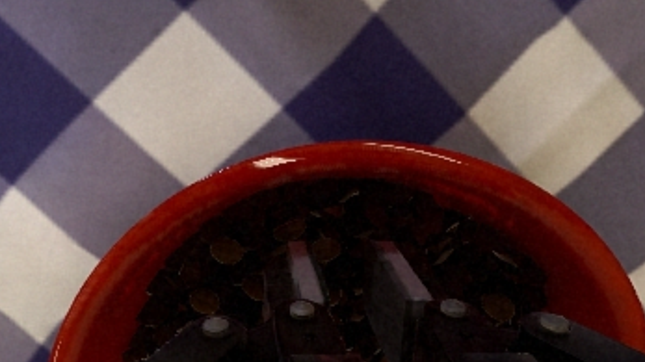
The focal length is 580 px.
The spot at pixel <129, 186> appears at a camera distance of 19cm.
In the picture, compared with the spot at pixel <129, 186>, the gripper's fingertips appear lower.
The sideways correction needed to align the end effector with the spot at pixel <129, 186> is 6cm to the left.
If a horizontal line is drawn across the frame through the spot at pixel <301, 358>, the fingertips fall above it.
